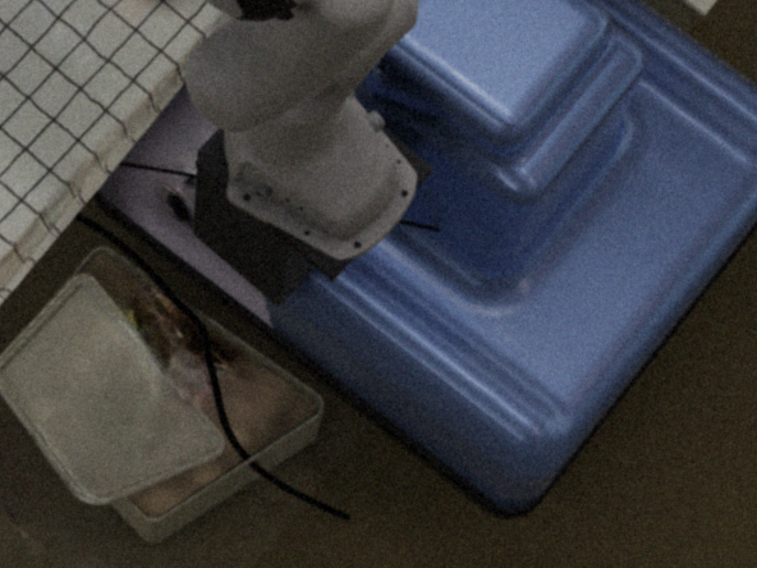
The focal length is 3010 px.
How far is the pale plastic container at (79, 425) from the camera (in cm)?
390.7
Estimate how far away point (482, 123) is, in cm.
336.6
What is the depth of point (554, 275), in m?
3.70
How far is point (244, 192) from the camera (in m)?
3.35
